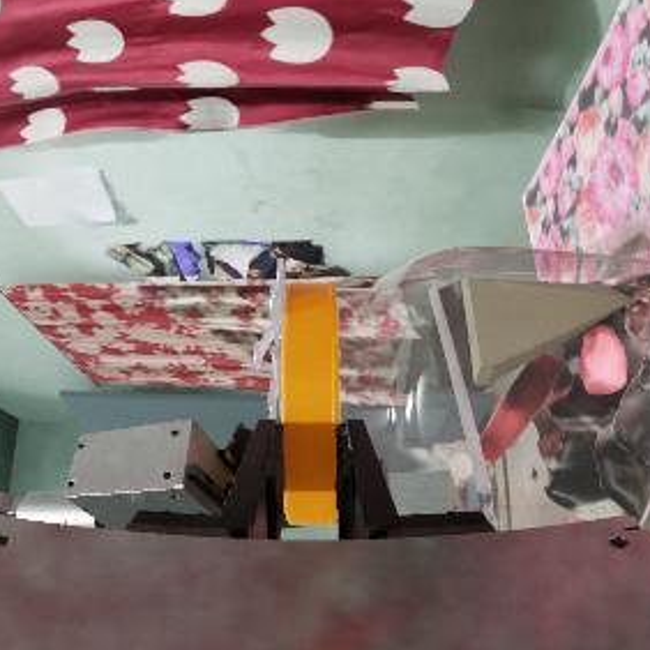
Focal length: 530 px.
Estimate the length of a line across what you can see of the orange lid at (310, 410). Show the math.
Actual span ≈ 10.2 cm
Edges: (310, 281), (310, 525)
Span in pixels = 525 - 281 = 244 px
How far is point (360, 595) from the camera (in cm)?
7.7
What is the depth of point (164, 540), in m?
0.093
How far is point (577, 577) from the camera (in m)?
0.076
